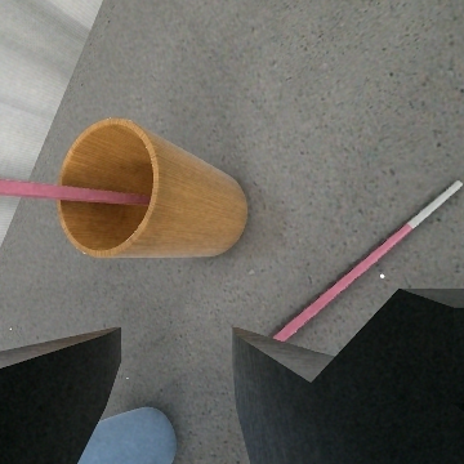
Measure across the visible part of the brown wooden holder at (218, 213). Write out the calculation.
Physical size: about 7.5 cm
Edges: (152, 133), (152, 257)
Size in pixels = 257 - 133 = 124 px
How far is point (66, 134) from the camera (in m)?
0.415
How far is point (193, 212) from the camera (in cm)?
21.0
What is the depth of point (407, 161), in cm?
23.4
